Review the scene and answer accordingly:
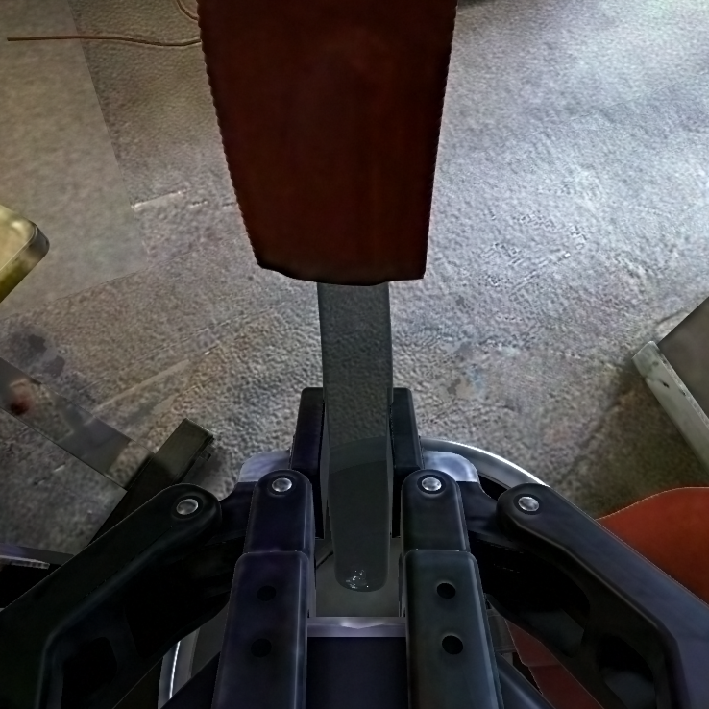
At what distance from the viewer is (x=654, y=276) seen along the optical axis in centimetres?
125.5

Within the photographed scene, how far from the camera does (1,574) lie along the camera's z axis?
74.3cm

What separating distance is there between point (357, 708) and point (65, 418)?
3.759 ft

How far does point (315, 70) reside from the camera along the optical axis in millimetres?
82

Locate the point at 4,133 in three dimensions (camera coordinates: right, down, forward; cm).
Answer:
(-94.0, -59.5, 150.4)

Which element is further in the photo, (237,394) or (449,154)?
(449,154)

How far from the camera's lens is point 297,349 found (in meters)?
1.213

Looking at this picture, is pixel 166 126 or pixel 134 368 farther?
pixel 166 126

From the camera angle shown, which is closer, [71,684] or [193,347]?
[71,684]

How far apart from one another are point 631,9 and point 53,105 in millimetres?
1669

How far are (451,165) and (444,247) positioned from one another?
0.248 metres

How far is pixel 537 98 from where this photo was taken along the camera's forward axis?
148.8 cm

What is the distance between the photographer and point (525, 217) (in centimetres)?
133.2

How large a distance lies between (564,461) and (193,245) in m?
0.955

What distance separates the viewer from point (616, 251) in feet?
4.216

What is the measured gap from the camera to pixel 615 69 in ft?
4.992

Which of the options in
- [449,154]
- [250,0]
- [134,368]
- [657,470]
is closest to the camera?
[250,0]

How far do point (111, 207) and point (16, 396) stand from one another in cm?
53.7

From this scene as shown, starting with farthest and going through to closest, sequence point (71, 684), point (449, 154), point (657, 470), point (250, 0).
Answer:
point (449, 154)
point (657, 470)
point (71, 684)
point (250, 0)

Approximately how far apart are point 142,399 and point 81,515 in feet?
0.822

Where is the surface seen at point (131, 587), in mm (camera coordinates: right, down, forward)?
(-38, 40, 96)

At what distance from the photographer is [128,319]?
1.258 m

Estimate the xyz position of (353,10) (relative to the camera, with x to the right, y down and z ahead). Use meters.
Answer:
(0.000, -0.048, 0.077)
